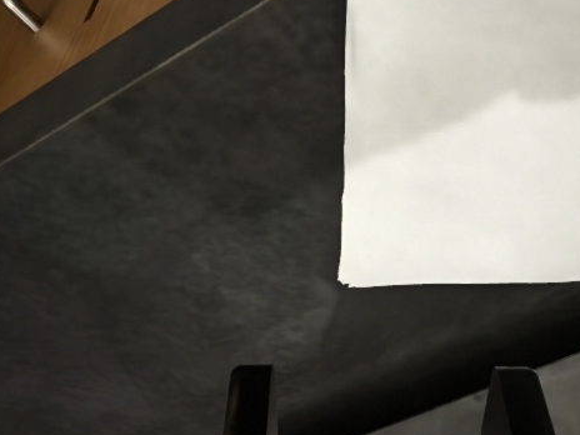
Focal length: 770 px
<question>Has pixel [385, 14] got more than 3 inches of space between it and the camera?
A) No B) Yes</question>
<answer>B</answer>
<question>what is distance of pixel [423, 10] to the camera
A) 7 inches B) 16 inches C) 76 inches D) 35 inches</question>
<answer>A</answer>
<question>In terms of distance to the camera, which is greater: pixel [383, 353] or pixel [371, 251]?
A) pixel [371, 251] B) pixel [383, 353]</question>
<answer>B</answer>
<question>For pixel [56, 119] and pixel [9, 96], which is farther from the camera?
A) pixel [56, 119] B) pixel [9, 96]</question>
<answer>B</answer>
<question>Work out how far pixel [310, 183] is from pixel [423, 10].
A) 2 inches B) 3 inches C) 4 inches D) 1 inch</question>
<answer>B</answer>
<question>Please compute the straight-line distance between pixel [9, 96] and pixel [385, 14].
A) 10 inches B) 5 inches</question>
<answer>A</answer>
